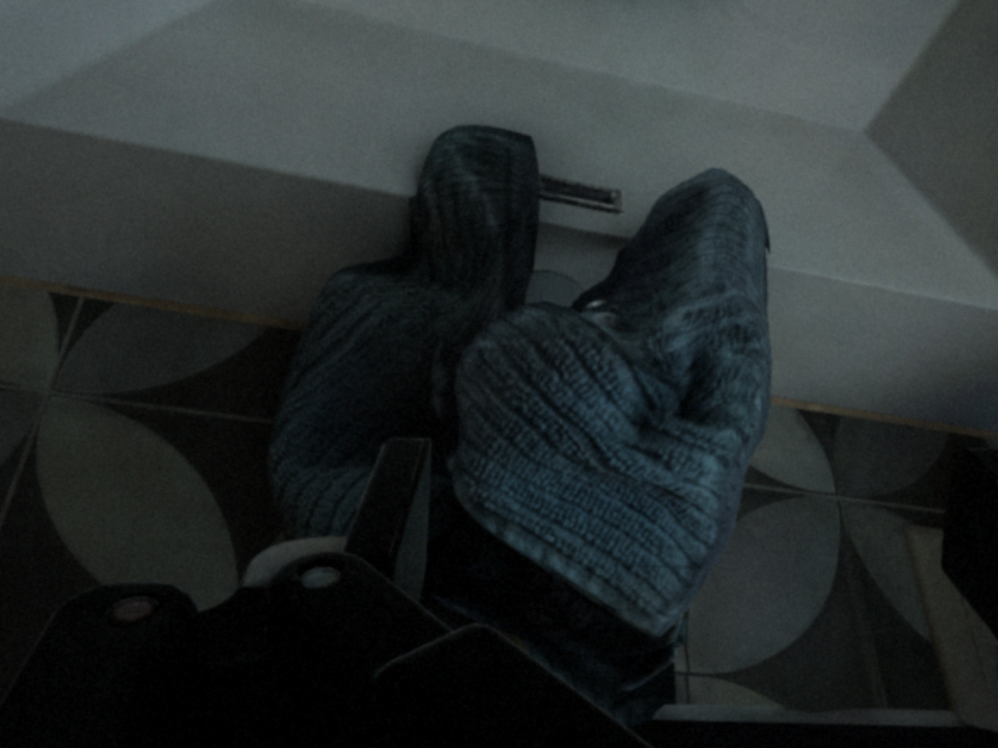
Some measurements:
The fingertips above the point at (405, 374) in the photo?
no
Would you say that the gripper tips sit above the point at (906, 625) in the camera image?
yes
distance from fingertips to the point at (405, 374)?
about 10.4 inches
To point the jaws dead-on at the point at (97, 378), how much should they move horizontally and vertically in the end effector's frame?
9.7 inches to the left / 4.2 inches down
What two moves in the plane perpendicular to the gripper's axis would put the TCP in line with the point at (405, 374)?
3.0 inches to the left / 3.0 inches down
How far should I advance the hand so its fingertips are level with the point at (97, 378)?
about 12.7 inches
